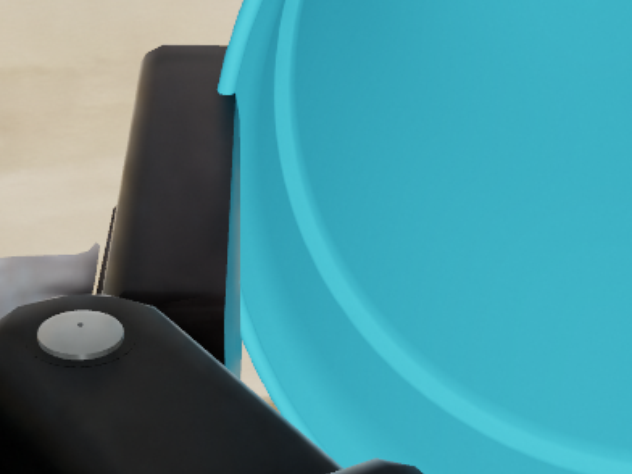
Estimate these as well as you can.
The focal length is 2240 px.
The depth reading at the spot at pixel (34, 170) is 52.2 cm.
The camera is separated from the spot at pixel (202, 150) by 14.0 cm.
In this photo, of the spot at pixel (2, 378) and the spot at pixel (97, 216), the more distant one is the spot at pixel (97, 216).
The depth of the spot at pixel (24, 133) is 51.7 cm.
